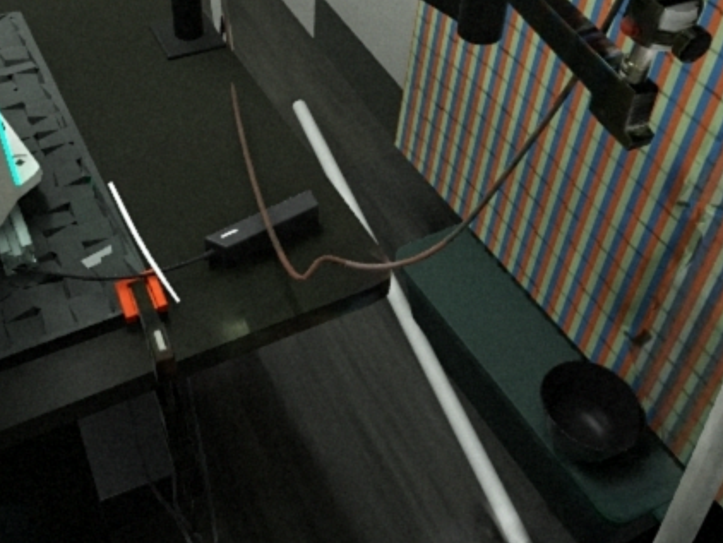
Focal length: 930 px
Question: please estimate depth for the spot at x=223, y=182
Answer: 3 feet

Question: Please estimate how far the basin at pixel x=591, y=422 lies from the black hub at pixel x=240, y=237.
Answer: 3 feet

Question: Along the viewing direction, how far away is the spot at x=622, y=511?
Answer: 4 feet

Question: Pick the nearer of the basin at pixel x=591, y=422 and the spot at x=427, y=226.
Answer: The basin at pixel x=591, y=422

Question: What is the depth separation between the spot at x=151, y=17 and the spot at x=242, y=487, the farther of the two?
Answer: 2 feet

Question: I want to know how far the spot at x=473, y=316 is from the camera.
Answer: 5 feet

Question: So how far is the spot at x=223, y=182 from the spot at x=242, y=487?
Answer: 3 feet

